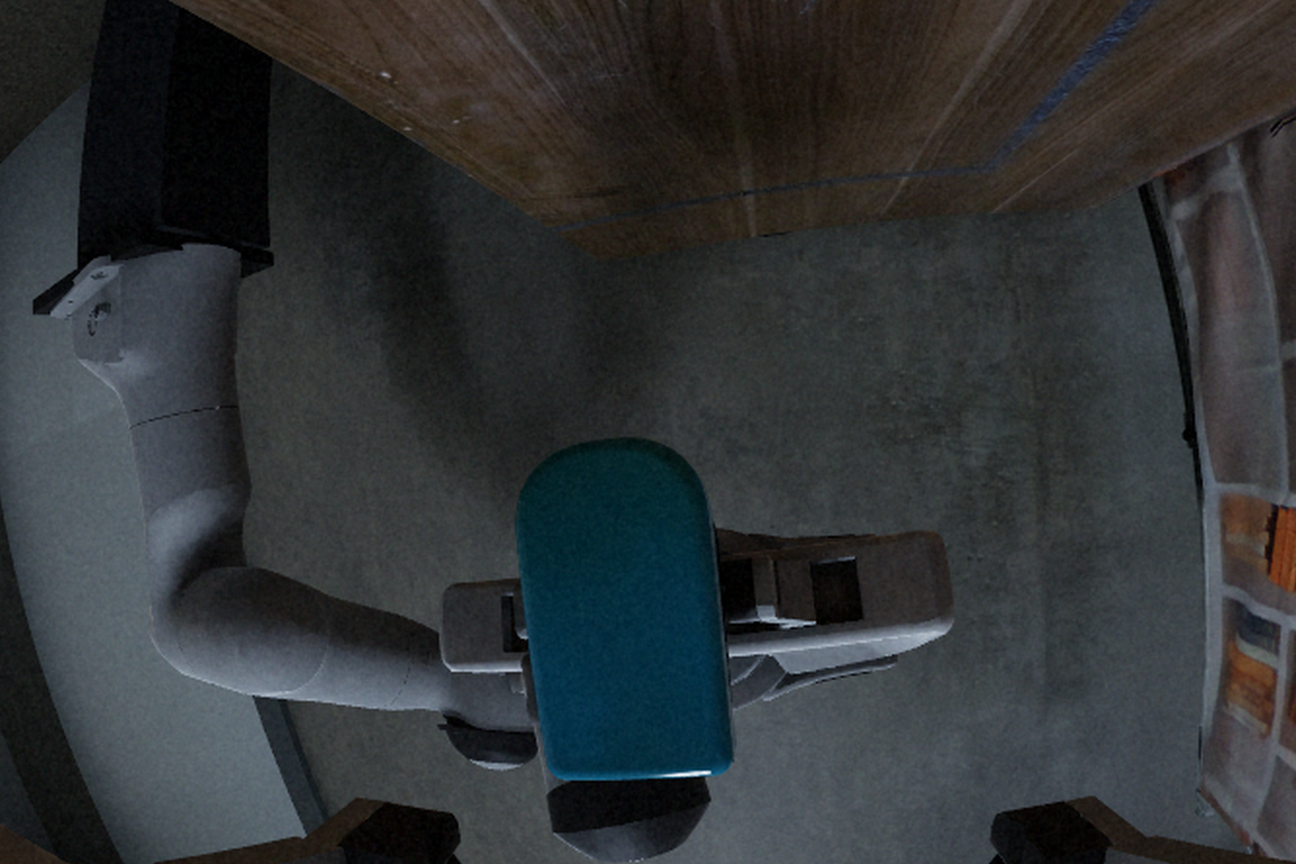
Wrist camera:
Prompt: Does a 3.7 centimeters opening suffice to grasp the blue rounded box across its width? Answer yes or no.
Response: No

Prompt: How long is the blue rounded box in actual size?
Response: 9.0 centimeters

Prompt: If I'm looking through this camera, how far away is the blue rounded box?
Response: 17.0 centimeters

